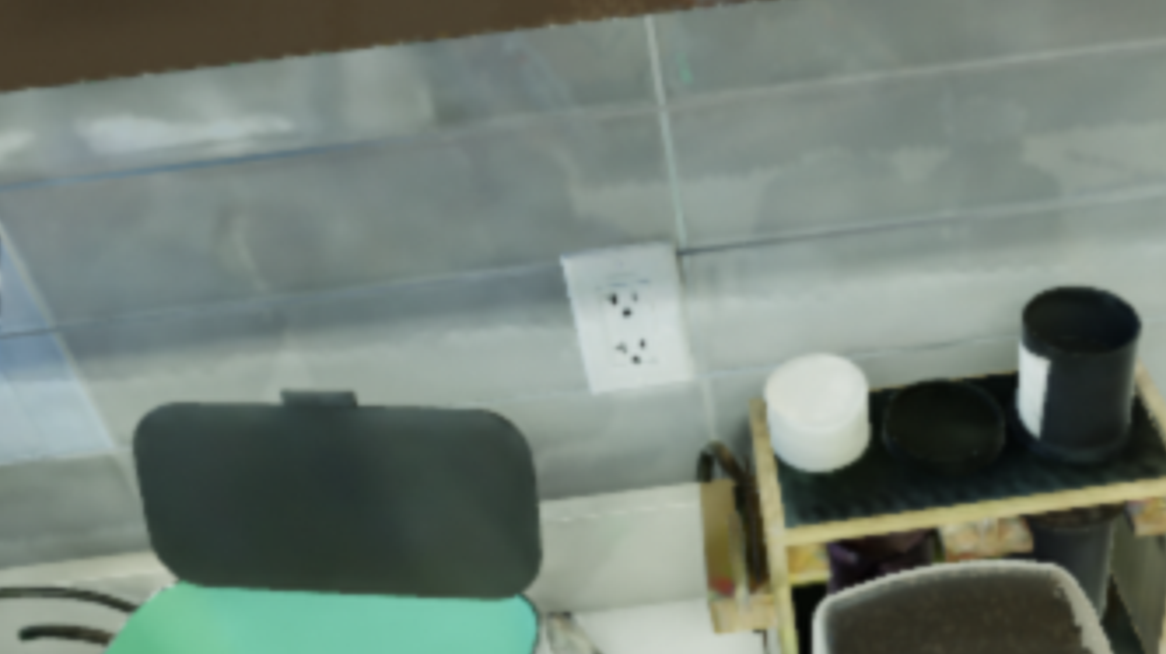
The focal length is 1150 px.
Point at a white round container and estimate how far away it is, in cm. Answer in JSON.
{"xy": [831, 414], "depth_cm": 69.6}
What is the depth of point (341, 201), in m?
0.694
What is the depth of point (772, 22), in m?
0.651
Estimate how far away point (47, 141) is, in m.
0.658
